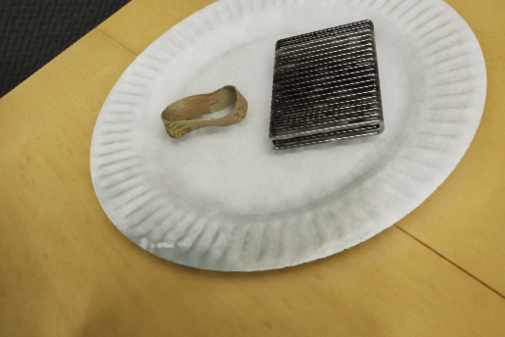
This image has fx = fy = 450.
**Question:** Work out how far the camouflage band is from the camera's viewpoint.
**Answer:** Roughly 10.7 inches

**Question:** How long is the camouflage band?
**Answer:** Roughly 2.0 inches

